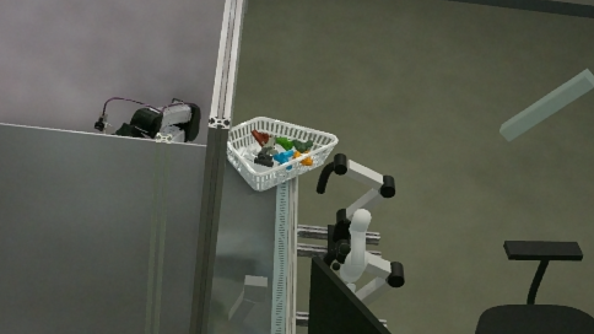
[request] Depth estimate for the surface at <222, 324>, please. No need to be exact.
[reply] 3.0 m.
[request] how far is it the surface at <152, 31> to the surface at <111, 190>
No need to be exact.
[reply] 1.3 m.
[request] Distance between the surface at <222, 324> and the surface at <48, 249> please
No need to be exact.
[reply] 0.8 m.
